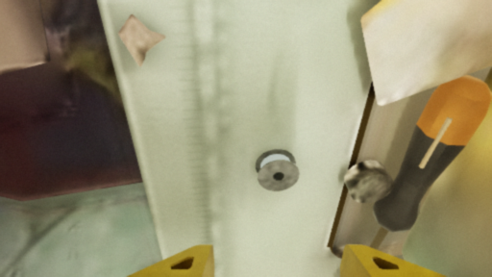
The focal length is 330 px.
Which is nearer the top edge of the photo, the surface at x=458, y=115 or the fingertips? The surface at x=458, y=115 is nearer the top of the photo than the fingertips.
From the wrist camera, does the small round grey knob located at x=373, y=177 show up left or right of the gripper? Right.
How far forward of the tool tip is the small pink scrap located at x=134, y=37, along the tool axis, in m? 0.056 meters ahead.
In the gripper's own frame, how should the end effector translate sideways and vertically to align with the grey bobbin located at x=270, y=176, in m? You'd move 0.003 meters to the right and 0.021 meters down.
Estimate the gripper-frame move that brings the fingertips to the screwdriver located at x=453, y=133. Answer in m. Using the gripper's own axes, the move from the fingertips to the screwdriver located at x=453, y=133 is 0.079 meters to the right, 0.011 meters up and 0.056 meters forward.
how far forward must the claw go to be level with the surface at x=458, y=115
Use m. The surface at x=458, y=115: 0.056 meters.
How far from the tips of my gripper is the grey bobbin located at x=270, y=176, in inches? roughly 2.8 inches
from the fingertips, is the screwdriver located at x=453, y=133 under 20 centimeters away Yes.
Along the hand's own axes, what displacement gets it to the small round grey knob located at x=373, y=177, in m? In the end effector's own frame, reaching the small round grey knob located at x=373, y=177 takes a move of 0.055 meters to the right, 0.022 meters down and 0.068 meters forward.
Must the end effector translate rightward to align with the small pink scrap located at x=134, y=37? No.
